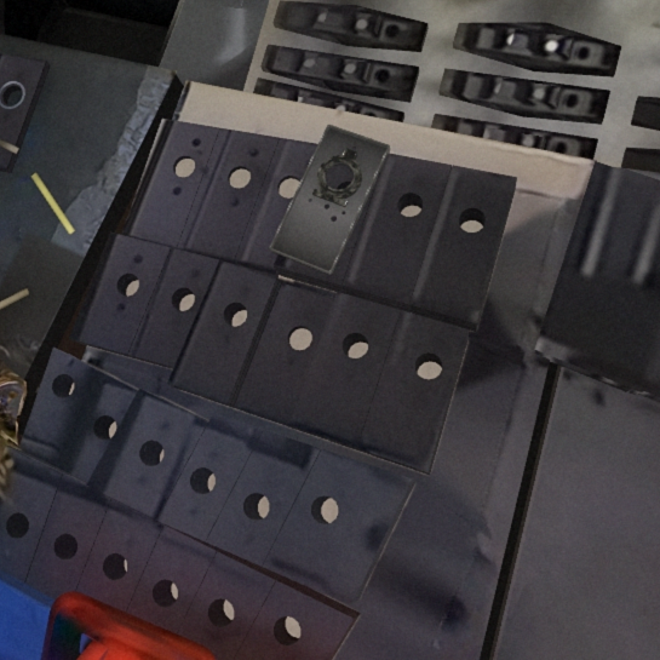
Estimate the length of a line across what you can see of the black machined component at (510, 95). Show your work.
True size ≈ 14.4 cm
Edge pixels: (439, 86), (606, 108)
Apparent size = √((606 − 439)² + (108 − 86)²) = 168 px
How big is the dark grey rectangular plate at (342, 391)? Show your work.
True size ≈ 10.4 cm
Edge pixels: (323, 437), (368, 300)
Apparent size = √((368 − 323)² + (437 − 300)²) = 144 px
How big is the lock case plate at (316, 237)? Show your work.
True size ≈ 10.9 cm
Edge pixels: (300, 262), (359, 134)
Apparent size = √((359 − 300)² + (262 − 134)²) = 141 px
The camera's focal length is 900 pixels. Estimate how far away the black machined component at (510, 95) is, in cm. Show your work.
Distance = focal length × true size ÷ apparent size = 900 × 14.4 ÷ 168 = 77.1 cm
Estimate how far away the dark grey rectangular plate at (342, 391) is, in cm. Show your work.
Distance = focal length × true size ÷ apparent size = 900 × 10.4 ÷ 144 = 65.0 cm
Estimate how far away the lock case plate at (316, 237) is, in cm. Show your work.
Distance = focal length × true size ÷ apparent size = 900 × 10.9 ÷ 141 = 69.6 cm
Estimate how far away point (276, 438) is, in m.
0.635
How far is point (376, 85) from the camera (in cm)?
84.0
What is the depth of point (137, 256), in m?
0.722
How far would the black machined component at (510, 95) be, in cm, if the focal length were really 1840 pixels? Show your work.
Distance = focal length × true size ÷ apparent size = 1840 × 14.4 ÷ 168 = 157.7 cm
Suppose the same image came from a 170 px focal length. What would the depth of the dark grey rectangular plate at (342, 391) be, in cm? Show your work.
Distance = focal length × true size ÷ apparent size = 170 × 10.4 ÷ 144 = 12.3 cm
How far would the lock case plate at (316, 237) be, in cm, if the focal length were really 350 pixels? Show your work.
Distance = focal length × true size ÷ apparent size = 350 × 10.9 ÷ 141 = 27.1 cm
